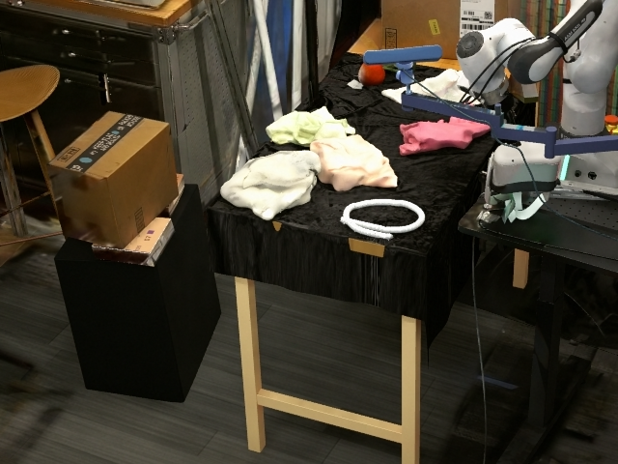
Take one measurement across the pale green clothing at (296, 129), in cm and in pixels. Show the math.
Physical size ~ 22.5 cm
Edges: (267, 134), (346, 121)
Size in the image = sqrt((346 - 267)**2 + (134 - 121)**2) = 80 px
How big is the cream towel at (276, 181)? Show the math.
Physical size ~ 25.5 cm
Edges: (231, 203), (320, 161)
Size in the image = sqrt((320 - 231)**2 + (203 - 161)**2) = 98 px
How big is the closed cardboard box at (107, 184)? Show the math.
Physical size ~ 44.1 cm
Edges: (61, 228), (170, 125)
Size in the image = sqrt((170 - 61)**2 + (228 - 125)**2) = 150 px
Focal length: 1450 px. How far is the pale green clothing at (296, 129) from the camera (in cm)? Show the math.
Distance = focal length * physical size / size in the image = 1450 * 22.5 / 80 = 407.8 cm
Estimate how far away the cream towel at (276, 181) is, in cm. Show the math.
Distance = focal length * physical size / size in the image = 1450 * 25.5 / 98 = 377.3 cm
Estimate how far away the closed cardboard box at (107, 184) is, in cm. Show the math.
Distance = focal length * physical size / size in the image = 1450 * 44.1 / 150 = 426.3 cm
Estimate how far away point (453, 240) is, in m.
3.781
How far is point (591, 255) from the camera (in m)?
3.558
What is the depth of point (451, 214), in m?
3.719
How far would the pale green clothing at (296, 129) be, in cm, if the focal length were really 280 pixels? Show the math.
Distance = focal length * physical size / size in the image = 280 * 22.5 / 80 = 78.8 cm
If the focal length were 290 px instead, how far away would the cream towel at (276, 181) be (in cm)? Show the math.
Distance = focal length * physical size / size in the image = 290 * 25.5 / 98 = 75.5 cm
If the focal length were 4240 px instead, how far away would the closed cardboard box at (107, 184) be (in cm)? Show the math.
Distance = focal length * physical size / size in the image = 4240 * 44.1 / 150 = 1246.6 cm
